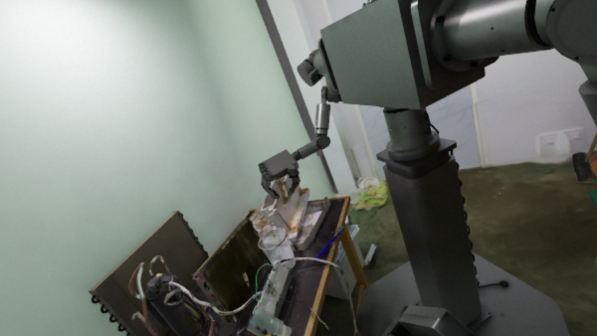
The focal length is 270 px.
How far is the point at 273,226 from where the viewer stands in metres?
1.271

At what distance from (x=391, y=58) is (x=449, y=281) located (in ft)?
2.301

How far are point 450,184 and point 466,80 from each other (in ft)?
0.975

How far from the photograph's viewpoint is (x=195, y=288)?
1068mm

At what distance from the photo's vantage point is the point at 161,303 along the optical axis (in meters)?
0.779

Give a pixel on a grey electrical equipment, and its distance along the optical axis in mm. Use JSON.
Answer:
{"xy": [262, 315], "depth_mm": 723}

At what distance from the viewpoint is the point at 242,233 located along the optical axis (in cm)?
96.1

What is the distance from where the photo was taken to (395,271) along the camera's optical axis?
4.108ft

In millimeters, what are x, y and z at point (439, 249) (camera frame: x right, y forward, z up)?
(405, 800, -234)

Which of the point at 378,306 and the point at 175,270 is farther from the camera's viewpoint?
the point at 378,306

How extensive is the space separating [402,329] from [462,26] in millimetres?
504

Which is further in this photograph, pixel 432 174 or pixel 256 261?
pixel 256 261

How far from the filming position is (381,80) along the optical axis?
614 mm

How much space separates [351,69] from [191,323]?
875mm

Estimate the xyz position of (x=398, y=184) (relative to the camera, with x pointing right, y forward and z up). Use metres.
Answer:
(0.281, 0.783, -0.047)

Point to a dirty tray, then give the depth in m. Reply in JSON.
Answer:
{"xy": [321, 207], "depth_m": 1.273}

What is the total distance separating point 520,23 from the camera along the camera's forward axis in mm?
355

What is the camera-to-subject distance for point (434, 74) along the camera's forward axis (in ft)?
1.594

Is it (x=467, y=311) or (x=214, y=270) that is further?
(x=467, y=311)
